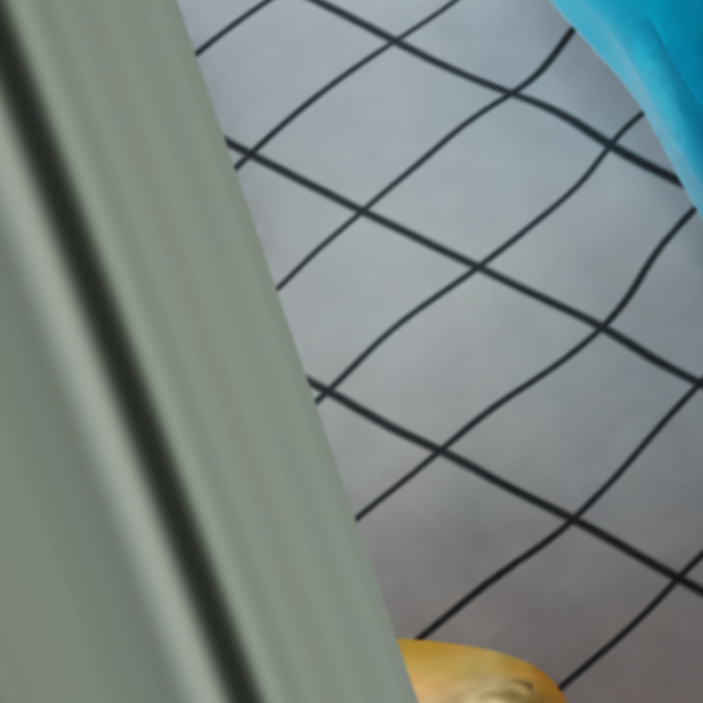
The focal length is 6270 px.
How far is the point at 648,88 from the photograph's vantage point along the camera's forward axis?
139.2 cm

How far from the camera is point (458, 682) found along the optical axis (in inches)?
47.80

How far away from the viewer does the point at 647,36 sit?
1392mm

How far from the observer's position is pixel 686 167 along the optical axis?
4.519 ft
